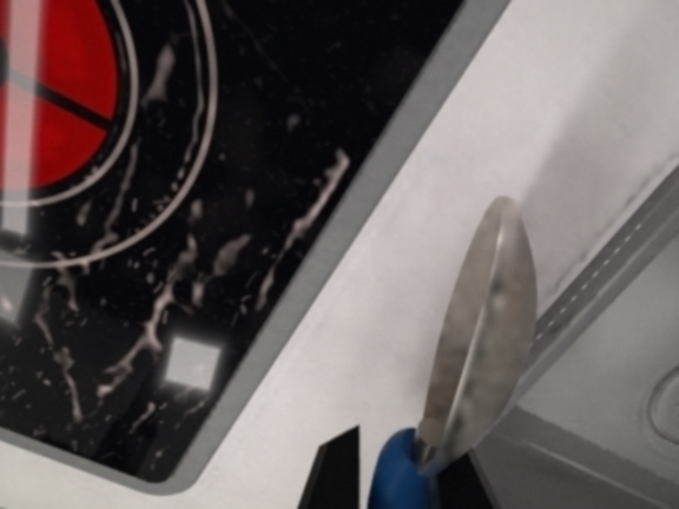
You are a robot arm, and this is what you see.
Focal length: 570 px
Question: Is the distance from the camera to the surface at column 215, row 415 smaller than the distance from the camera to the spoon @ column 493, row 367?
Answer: No

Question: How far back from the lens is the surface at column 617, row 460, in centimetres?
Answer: 23.8

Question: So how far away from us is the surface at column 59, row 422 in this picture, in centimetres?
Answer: 16.1

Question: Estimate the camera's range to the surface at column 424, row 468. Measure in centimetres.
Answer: 10.3

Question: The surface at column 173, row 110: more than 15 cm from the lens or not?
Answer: No

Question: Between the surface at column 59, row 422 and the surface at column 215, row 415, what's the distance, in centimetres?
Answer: 4.2

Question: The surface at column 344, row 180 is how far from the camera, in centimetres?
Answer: 12.3

